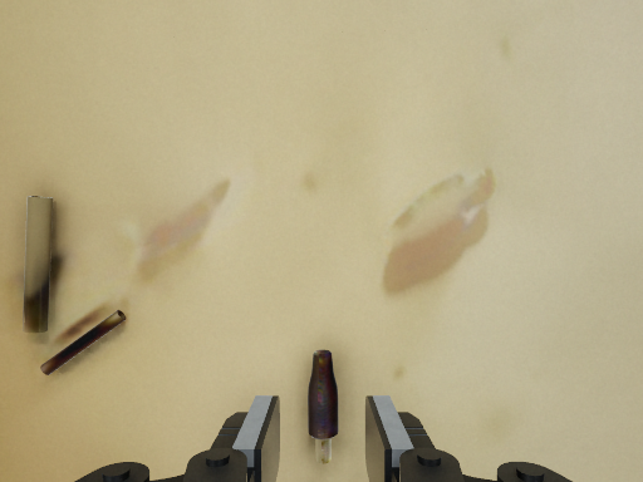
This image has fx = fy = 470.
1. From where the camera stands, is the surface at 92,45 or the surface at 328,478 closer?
the surface at 92,45
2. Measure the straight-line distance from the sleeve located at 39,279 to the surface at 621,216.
19.8 cm
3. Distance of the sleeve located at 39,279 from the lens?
14.6 cm
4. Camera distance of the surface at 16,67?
14.3 cm
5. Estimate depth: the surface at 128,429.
16.0 cm
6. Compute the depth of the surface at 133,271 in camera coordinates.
15.4 cm
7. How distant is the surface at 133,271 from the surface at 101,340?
2.6 cm
